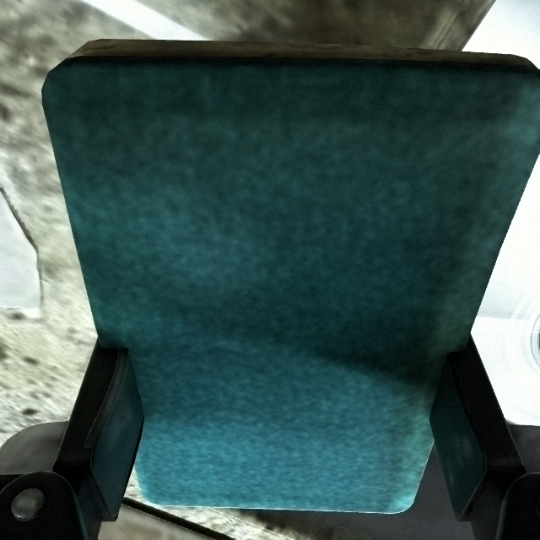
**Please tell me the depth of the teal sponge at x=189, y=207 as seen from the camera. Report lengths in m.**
The teal sponge at x=189, y=207 lies at roughly 0.08 m from the camera.

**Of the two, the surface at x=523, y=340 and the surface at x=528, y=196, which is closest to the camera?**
Depth-wise, of the surface at x=523, y=340 and the surface at x=528, y=196, the nearer is the surface at x=528, y=196.

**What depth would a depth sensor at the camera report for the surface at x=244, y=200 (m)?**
Measured from the camera, the surface at x=244, y=200 is 0.08 m away.

